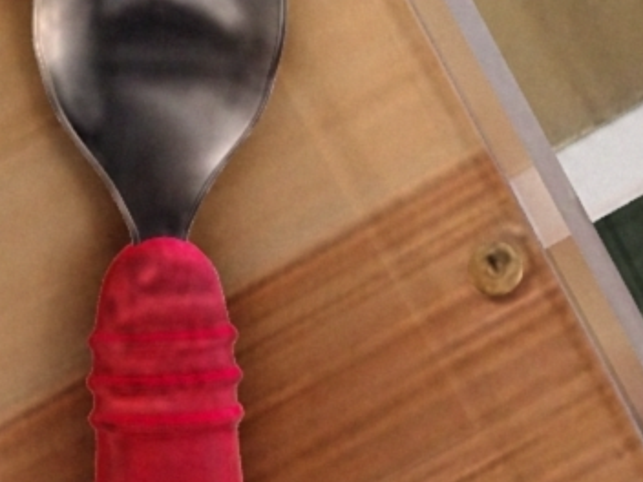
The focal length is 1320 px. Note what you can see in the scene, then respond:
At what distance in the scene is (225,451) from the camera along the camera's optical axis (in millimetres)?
158

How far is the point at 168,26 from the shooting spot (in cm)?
16.1

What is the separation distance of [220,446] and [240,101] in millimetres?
42

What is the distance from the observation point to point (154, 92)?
0.531 ft

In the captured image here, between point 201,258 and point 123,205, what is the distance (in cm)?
1.2

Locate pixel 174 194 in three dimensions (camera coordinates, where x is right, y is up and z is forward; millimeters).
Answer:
(-18, 6, 161)

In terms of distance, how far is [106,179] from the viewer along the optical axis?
16.0 cm

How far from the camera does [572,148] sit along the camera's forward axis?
0.825 feet

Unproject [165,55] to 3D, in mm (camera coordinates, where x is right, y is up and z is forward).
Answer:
(-19, 23, 162)

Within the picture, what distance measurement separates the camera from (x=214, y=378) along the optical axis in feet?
0.520

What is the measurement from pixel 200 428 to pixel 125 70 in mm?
45

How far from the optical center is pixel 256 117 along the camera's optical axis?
16.3cm

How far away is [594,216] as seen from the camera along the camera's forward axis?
25.4 cm
